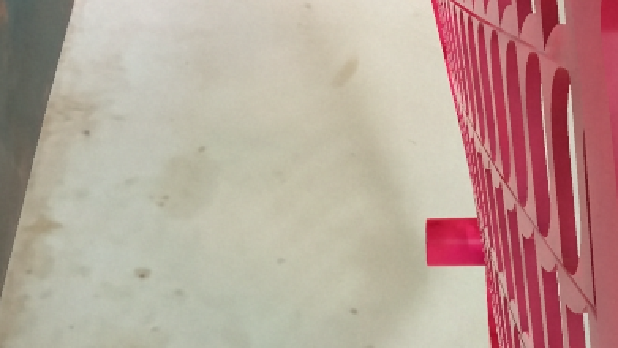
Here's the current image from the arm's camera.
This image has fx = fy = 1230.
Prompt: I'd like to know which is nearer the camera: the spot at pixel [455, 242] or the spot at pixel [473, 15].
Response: The spot at pixel [473, 15]

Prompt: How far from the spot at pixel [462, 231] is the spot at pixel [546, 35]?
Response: 0.521 m

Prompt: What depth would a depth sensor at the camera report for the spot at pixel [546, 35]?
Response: 0.238 m

